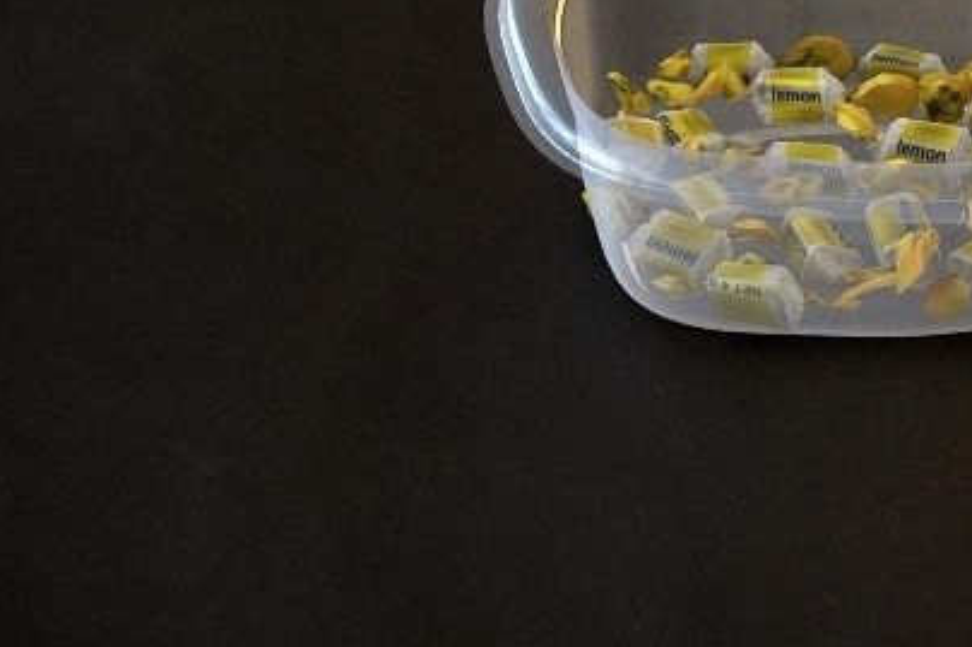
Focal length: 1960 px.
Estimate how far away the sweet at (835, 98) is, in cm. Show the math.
Actual size ≈ 5.8 cm
Endpoints: (698, 88), (916, 105)
Size in pixels = √((916 − 698)² + (105 − 88)²) = 219 px
Depth = focal length × actual size / size in pixels = 1960 × 5.8 / 219 = 51.9 cm
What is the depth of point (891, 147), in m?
0.49
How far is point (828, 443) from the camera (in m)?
0.41
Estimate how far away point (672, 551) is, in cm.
38.7
